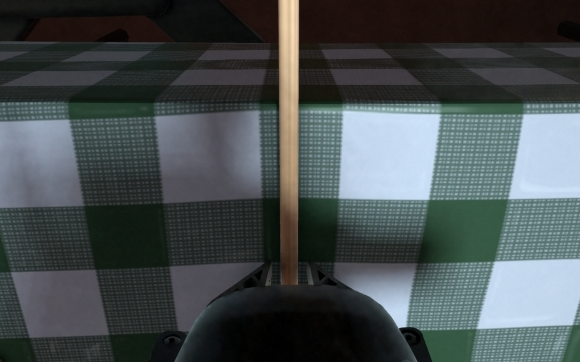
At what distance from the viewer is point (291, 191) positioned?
6.85 inches

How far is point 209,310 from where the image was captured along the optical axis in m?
0.062

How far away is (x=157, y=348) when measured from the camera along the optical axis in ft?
0.413

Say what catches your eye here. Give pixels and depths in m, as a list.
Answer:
- wooden chopstick (286, 13): 0.150 m

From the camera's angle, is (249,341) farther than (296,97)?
No

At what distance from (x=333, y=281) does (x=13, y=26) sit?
756 millimetres

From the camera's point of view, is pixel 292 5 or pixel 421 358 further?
pixel 292 5

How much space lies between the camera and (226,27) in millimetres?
748

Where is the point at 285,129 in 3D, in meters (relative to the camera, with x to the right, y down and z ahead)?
(-0.002, -0.017, 0.165)

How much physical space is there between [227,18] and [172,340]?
0.675m

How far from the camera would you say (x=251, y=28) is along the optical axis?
2.530ft

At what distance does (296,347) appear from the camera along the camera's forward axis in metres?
0.050

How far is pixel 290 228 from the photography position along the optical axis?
18.0 cm

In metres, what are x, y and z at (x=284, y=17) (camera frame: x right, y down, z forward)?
(-0.002, -0.048, 0.150)

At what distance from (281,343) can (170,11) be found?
75.5 centimetres

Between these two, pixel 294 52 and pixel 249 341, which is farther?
pixel 294 52

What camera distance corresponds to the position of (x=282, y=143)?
16.7 cm
